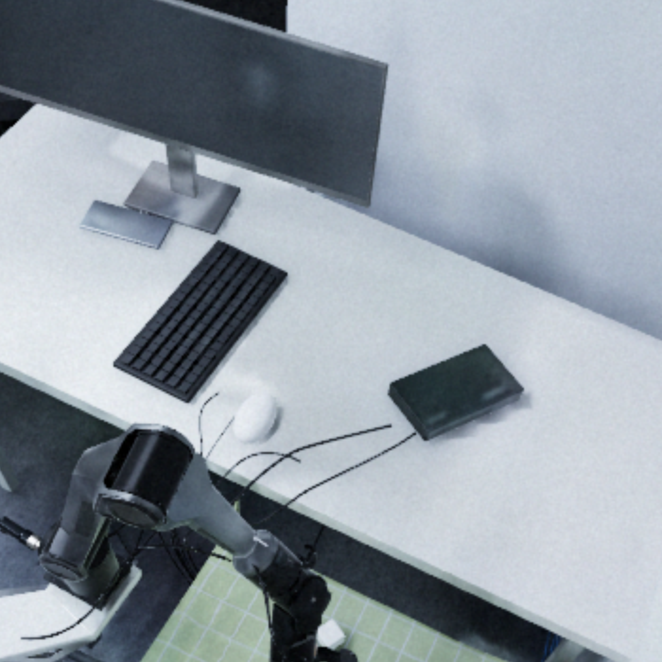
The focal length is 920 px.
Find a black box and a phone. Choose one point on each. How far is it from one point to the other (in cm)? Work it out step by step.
Black box: pixel (460, 390), depth: about 151.7 cm
Phone: pixel (97, 214), depth: about 164.9 cm
Difference across the image: about 72.0 cm
Depth difference = 164.9 - 151.7 = 13.2 cm
Straight-line distance = sqrt(difference across the image^2 + depth difference^2) = sqrt(72.0^2 + 13.2^2) = 73.2 cm
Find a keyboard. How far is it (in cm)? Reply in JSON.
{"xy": [176, 330], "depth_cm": 153.7}
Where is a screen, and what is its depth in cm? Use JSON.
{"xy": [331, 144], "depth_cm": 147.2}
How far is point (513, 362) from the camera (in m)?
1.60
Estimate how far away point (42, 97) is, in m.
1.58
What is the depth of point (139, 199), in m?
1.68
